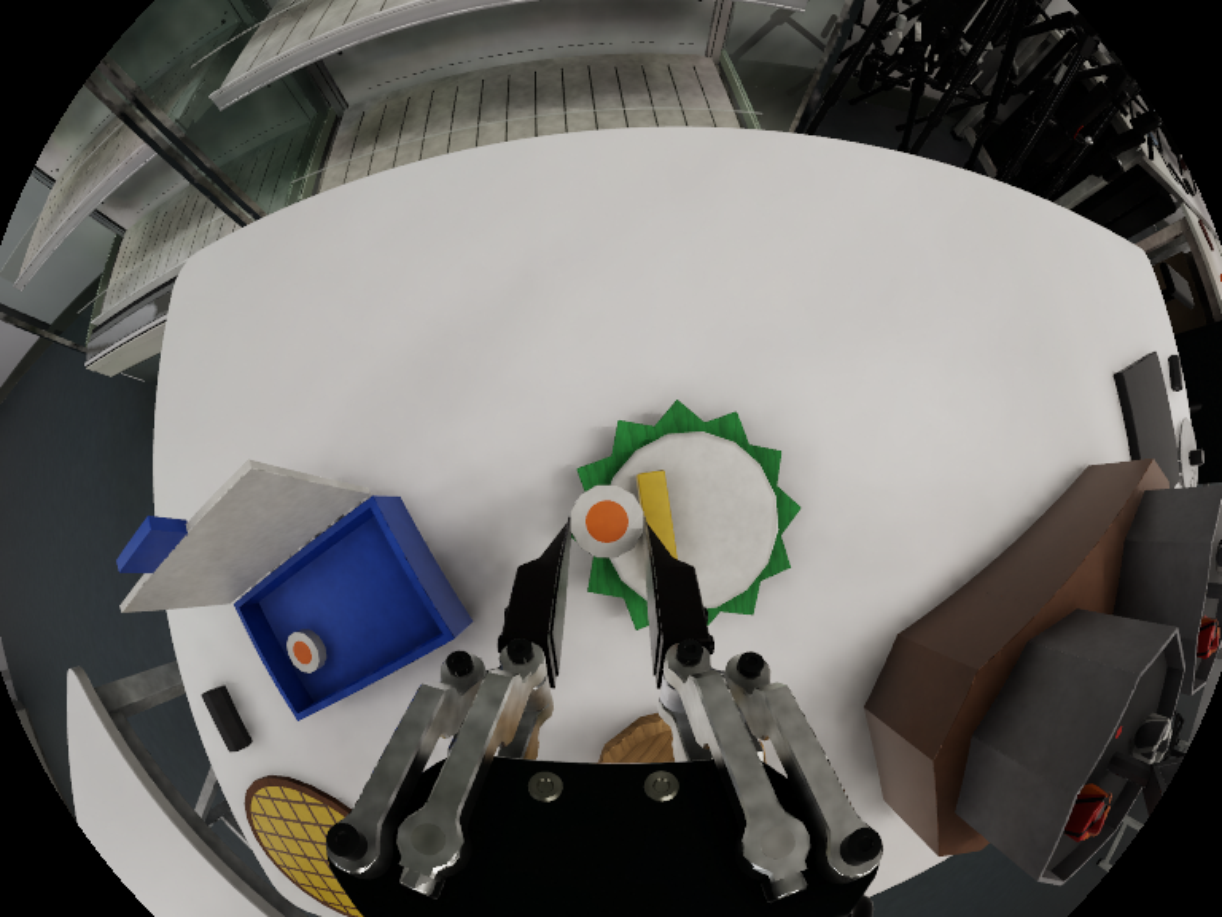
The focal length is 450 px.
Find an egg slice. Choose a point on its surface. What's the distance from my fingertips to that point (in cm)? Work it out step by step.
Where the fingertips would meet: pixel (607, 522), depth ≈ 15.2 cm
Egg slice: pixel (607, 507), depth ≈ 14.5 cm
Ahead = object depth − fingertip depth = 14.5 − 15.2 = -0.7 cm
Right of the fingertips ≈ 0.0 cm
Down from the fingertips ≈ -0.6 cm
Total distance = √(ahead² + right² + down²) = √((-0.7)² + 0.0² + (-0.6)²) = 0.9 cm
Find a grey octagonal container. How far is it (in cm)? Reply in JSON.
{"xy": [1035, 729], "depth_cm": 10.4}
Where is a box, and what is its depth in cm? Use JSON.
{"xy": [403, 597], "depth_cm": 20.0}
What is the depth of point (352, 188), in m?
0.23
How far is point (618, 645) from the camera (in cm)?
21.2
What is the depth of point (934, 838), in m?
0.13
